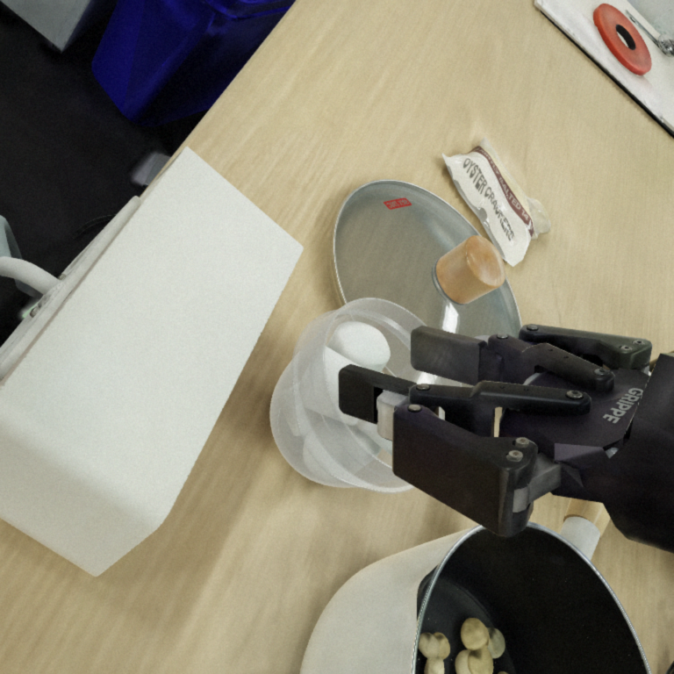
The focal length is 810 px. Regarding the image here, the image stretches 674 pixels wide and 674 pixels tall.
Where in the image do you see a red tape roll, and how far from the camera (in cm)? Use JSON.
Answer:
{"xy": [616, 19], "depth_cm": 95.8}

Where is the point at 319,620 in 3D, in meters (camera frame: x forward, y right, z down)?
(0.373, -0.008, 0.131)

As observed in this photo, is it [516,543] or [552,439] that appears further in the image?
[516,543]

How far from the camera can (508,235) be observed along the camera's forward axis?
2.018 ft

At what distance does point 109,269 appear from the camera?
322 mm

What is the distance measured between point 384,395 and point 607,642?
19.5cm

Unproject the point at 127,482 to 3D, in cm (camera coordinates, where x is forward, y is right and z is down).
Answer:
(29.1, -7.6, 5.2)

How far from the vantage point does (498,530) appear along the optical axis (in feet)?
0.90

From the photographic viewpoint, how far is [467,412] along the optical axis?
1.025ft

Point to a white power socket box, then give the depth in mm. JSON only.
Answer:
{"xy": [134, 369], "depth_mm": 311}

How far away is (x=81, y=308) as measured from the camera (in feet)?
1.01

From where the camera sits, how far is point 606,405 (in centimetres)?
30.9

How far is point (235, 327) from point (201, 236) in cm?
4.5

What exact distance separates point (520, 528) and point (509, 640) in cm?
20.4

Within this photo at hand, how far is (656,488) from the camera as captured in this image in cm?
27.0

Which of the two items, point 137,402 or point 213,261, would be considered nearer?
point 137,402

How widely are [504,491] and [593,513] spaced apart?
181 millimetres

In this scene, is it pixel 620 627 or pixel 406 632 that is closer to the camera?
pixel 406 632

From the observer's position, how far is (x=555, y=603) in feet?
1.39
